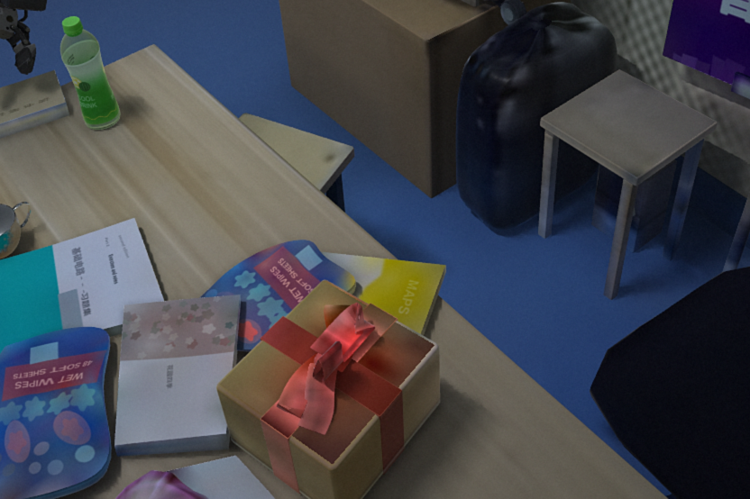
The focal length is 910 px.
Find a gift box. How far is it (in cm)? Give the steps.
Pixel: (345, 397)
Edges: (269, 469), (391, 315)
Span in the image = sqrt((391 - 269)^2 + (469 - 315)^2) = 196 px
Actual span ≈ 23.0 cm
Depth = focal length * actual span / span in the image = 910 * 23.0 / 196 = 106.8 cm
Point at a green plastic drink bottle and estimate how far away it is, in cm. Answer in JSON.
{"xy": [75, 49], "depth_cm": 150.0}
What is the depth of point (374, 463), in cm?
103.8
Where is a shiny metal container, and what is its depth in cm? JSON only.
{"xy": [2, 224], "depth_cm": 142.6}
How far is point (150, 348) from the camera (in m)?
1.21
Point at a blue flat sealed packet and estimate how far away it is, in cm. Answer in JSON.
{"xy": [28, 397], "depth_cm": 116.3}
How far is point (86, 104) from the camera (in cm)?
157.4
